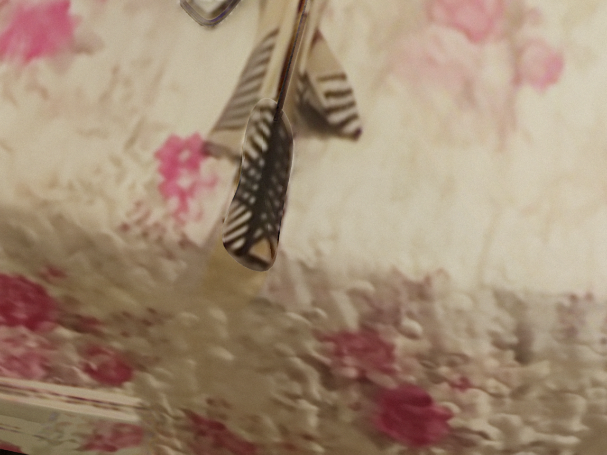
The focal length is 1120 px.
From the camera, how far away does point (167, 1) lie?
2.804ft

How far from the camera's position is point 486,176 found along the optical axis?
28.49 inches

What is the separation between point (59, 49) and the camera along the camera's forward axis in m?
0.819

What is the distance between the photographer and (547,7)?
0.838m

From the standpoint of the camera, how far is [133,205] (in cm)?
74.8

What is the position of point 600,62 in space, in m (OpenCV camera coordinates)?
(0.210, -0.117, 0.795)

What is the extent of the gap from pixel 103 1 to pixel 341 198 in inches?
10.57

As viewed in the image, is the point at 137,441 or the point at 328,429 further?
the point at 137,441

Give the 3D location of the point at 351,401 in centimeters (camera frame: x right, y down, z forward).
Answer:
(3.5, 12.6, 81.2)

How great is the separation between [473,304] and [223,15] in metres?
0.292

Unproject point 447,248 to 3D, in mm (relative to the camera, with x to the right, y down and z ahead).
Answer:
(91, 13, 711)

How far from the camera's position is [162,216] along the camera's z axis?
2.444ft

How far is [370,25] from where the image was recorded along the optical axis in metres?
0.829

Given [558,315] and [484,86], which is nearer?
[558,315]

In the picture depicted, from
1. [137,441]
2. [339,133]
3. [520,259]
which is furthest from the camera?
[137,441]

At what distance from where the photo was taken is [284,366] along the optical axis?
2.635 ft

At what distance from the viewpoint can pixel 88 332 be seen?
2.739ft

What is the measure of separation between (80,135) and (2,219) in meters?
0.080

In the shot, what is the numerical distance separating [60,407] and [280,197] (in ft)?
1.064

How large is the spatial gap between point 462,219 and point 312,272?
103 millimetres

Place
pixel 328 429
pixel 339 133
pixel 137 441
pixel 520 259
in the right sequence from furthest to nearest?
pixel 137 441 → pixel 328 429 → pixel 339 133 → pixel 520 259

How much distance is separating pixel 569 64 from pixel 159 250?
1.038ft

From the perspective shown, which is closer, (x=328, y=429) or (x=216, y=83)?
(x=216, y=83)
